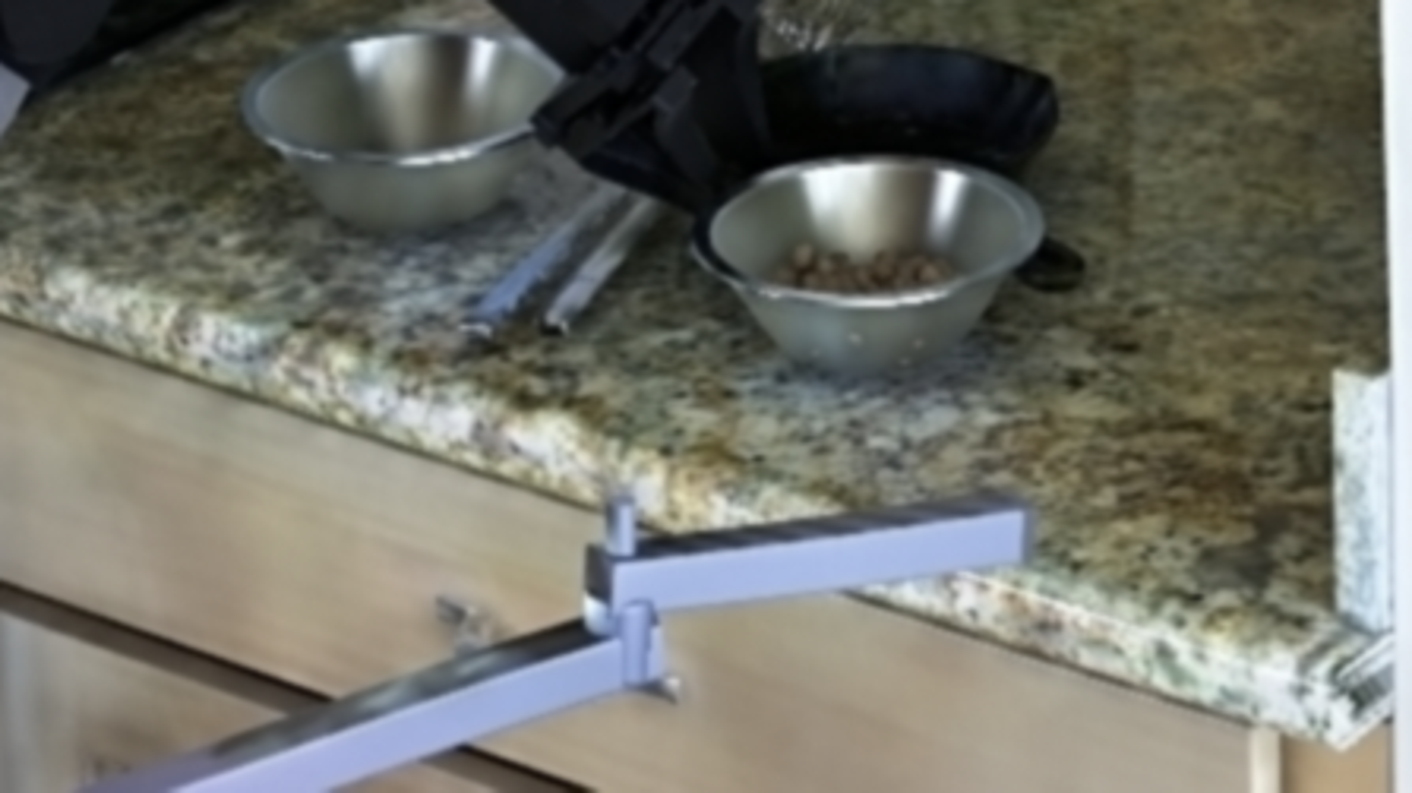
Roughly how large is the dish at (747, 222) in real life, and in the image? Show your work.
Physical size ≈ 12.6 cm
Opposite edges: (702, 263), (1019, 263)
Apparent size = 1019 - 702 = 317 px
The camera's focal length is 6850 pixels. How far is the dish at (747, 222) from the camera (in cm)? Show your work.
Distance = focal length * physical size / apparent size = 6850 * 12.6 / 317 = 272.3 cm
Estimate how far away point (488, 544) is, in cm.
275.8
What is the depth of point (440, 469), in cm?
275.9
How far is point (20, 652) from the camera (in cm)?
296.4
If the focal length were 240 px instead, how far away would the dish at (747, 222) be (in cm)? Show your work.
Distance = focal length * physical size / apparent size = 240 * 12.6 / 317 = 9.5 cm
